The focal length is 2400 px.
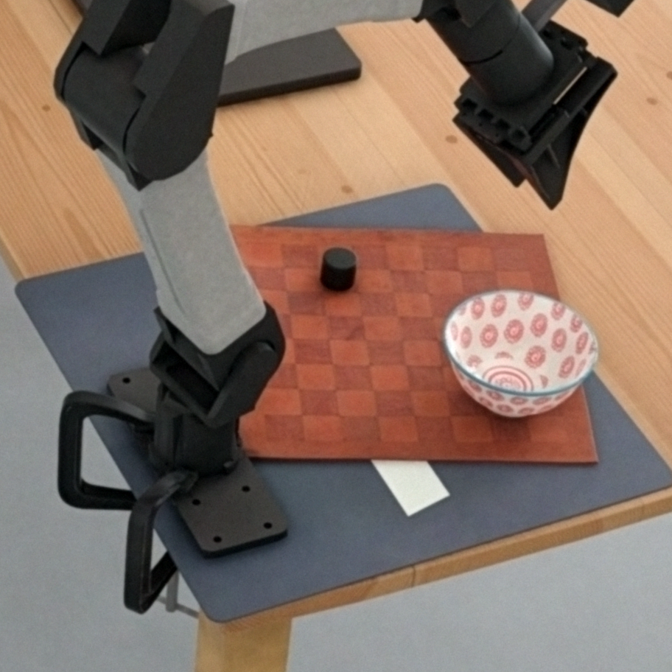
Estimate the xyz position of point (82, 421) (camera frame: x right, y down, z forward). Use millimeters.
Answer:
(-191, 64, 1806)

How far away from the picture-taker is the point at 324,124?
214.8 cm

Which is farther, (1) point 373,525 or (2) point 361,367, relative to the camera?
(2) point 361,367

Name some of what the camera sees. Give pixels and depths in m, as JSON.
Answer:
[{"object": "black cylinder", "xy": [340, 259], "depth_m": 1.962}, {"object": "white bowl", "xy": [516, 341], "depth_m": 1.910}]

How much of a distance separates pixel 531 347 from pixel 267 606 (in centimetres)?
33.8

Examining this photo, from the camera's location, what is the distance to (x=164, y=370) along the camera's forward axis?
176.6 cm

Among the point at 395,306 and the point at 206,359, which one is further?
the point at 395,306

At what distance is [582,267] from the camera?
2029mm

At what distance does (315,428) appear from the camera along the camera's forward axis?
1.847 metres

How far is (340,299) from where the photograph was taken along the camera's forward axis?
1.964 m

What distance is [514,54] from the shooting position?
67.69 inches

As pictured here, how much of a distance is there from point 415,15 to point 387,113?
54.6cm

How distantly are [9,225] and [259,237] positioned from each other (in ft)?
0.683

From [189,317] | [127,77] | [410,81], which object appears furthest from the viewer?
[410,81]

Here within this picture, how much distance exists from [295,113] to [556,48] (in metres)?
0.439

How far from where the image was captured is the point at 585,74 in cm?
176.9

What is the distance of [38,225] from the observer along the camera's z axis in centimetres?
200.6

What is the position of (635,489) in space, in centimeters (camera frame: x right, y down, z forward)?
(22.8, 11.7, 183.3)
